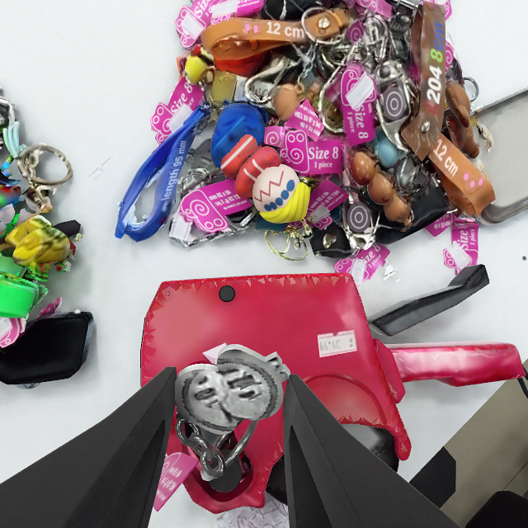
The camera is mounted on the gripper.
fingertip approach offset of the brown lettered key fob at pixel x=431, y=124 (millimeters)	144
sideways and up-down fingertip shift to the brown lettered key fob at pixel x=431, y=124 (millimeters; count right and up as positive)	+120, +74
